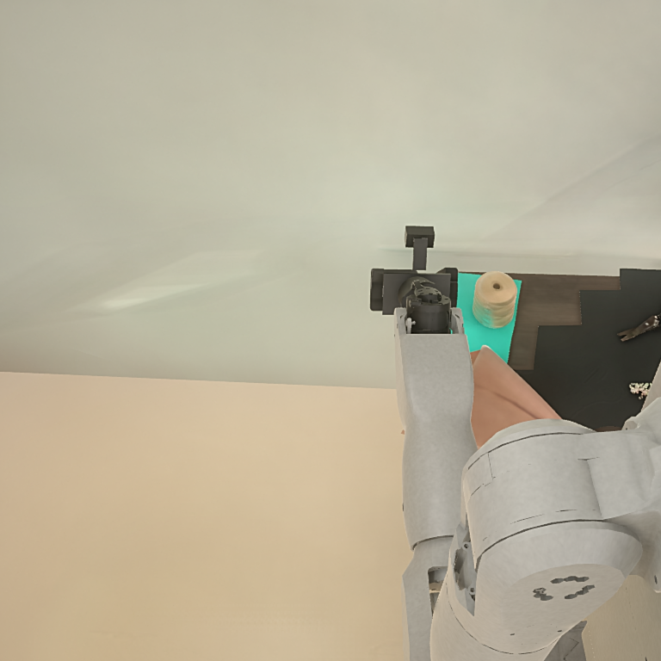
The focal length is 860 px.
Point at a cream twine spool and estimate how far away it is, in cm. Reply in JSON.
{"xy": [498, 309], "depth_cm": 152.4}
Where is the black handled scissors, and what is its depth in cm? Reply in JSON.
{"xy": [632, 332], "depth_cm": 155.7}
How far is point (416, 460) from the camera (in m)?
1.060
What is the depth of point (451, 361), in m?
1.123
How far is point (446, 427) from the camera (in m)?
1.075
